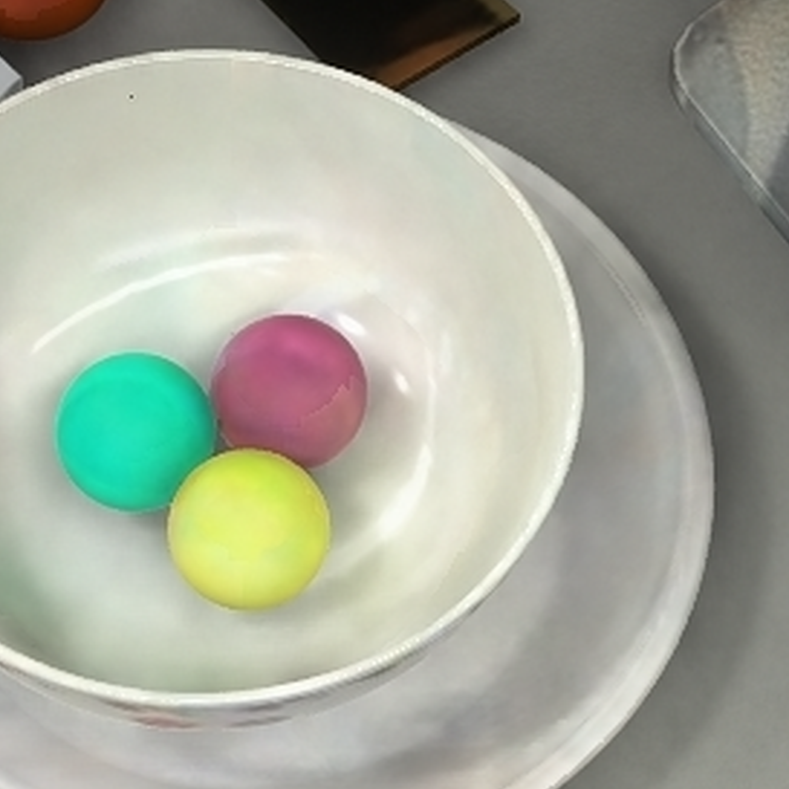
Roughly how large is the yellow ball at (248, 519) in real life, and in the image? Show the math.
Actual size ≈ 3.9 cm
Edge pixels: (248, 448), (248, 609)
Apparent size = 609 - 448 = 161 px
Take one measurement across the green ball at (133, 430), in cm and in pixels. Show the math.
Actual size ≈ 3.9 cm
Edge pixels: (78, 486), (190, 374)
Apparent size = sqrt((190 - 78)^2 + (486 - 374)^2) = 158 px
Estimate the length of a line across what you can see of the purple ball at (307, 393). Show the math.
Actual size ≈ 3.9 cm
Edge pixels: (214, 366), (366, 410)
Apparent size = sqrt((366 - 214)^2 + (410 - 366)^2) = 158 px
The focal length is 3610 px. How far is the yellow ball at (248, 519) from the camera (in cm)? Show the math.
Depth = focal length * actual size / apparent size = 3610 * 3.9 / 161 = 87.4 cm
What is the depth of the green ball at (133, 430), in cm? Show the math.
Depth = focal length * actual size / apparent size = 3610 * 3.9 / 158 = 89.1 cm
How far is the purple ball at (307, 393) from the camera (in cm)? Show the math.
Depth = focal length * actual size / apparent size = 3610 * 3.9 / 158 = 89.1 cm
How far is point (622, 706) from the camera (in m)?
0.865
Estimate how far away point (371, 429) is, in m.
0.911
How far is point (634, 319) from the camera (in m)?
0.920
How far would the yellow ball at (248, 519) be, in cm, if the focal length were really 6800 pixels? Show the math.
Depth = focal length * actual size / apparent size = 6800 * 3.9 / 161 = 164.7 cm
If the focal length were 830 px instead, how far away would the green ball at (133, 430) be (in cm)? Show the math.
Depth = focal length * actual size / apparent size = 830 * 3.9 / 158 = 20.5 cm
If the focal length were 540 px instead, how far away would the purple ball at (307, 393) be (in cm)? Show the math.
Depth = focal length * actual size / apparent size = 540 * 3.9 / 158 = 13.3 cm
